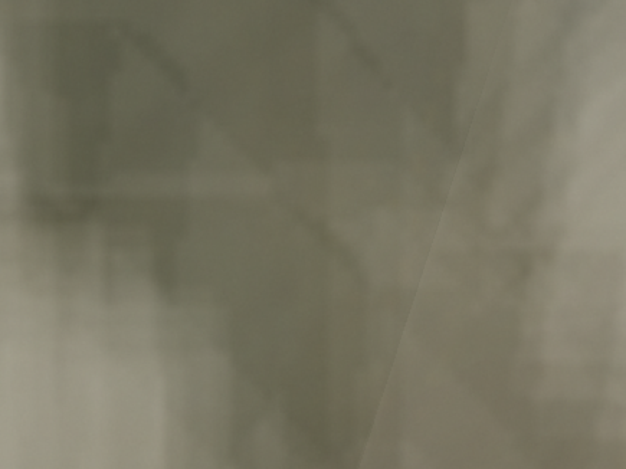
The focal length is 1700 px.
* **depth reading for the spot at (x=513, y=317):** 94 millimetres
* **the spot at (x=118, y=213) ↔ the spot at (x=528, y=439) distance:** 27 millimetres
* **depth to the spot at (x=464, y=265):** 93 millimetres
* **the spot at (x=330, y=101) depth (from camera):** 89 millimetres
